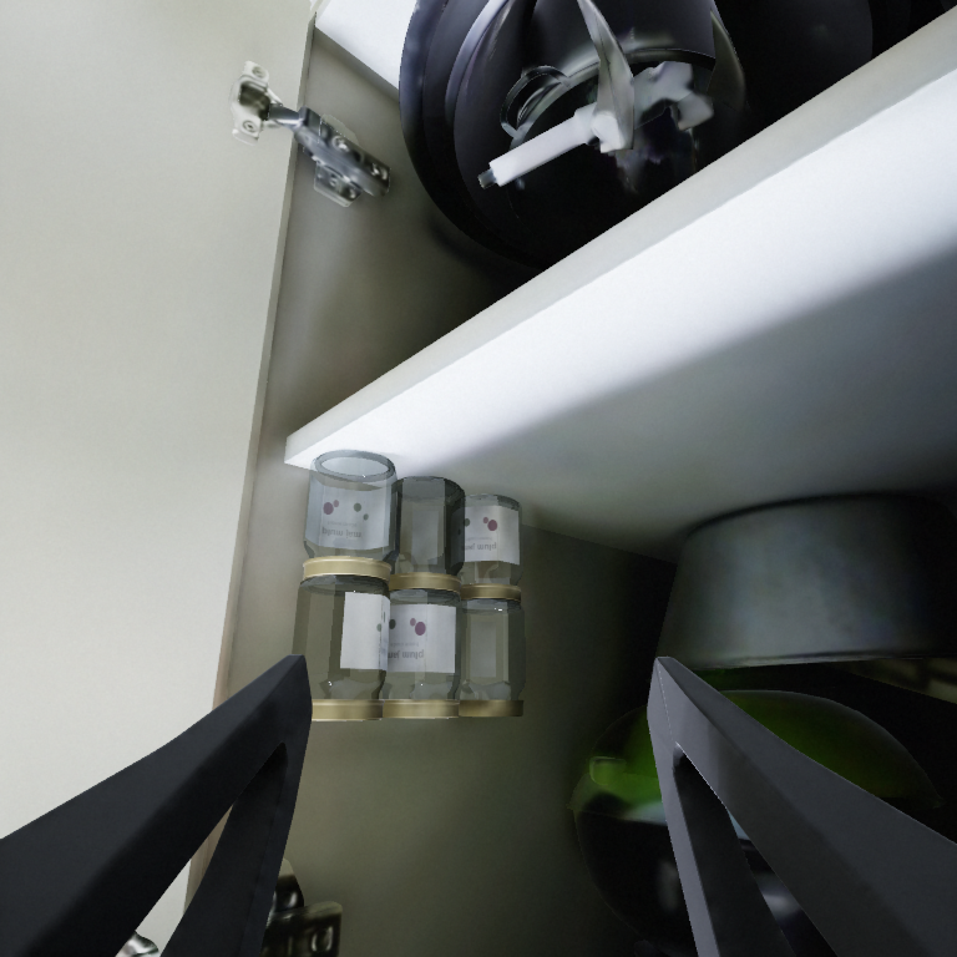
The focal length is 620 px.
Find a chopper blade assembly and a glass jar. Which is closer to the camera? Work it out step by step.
Chopper blade assembly: pixel (636, 97), depth ≈ 35.1 cm
Glass jar: pixel (325, 613), depth ≈ 31.0 cm
Compare the depths: 31.0 < 35.1
Answer: glass jar
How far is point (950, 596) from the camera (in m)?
0.361
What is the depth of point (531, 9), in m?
0.448
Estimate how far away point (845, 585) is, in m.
0.375
